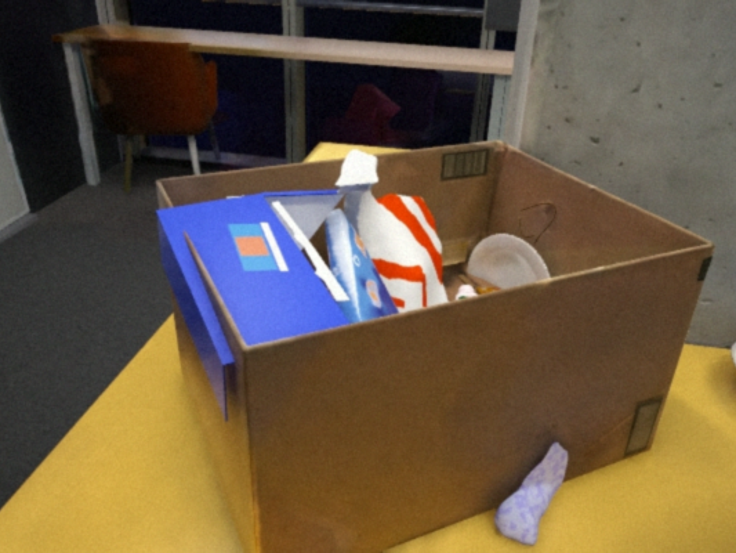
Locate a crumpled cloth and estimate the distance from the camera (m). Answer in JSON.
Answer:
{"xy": [524, 510], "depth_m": 0.642}

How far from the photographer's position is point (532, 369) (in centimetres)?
59.8

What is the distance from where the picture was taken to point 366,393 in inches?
20.51

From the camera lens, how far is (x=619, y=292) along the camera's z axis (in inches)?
23.68

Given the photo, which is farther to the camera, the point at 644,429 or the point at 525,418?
the point at 644,429

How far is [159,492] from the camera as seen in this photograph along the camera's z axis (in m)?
0.68

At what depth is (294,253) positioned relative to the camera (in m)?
0.60

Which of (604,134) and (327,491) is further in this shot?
(604,134)

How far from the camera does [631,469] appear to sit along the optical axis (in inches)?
28.72

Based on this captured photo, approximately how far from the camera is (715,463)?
2.428 ft

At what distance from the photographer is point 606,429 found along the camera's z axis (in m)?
0.69

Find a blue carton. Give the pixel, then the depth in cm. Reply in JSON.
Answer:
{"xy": [268, 257], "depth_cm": 59.5}

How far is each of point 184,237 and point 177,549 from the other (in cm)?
29.7

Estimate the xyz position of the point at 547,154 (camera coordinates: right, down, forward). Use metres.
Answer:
(0.240, -0.163, 0.869)

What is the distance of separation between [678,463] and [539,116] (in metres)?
0.46

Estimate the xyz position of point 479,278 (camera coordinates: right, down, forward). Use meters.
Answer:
(0.160, 0.003, 0.934)

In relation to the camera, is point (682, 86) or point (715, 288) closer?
point (682, 86)

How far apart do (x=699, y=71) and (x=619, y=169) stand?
0.482ft

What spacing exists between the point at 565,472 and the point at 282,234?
0.39 meters
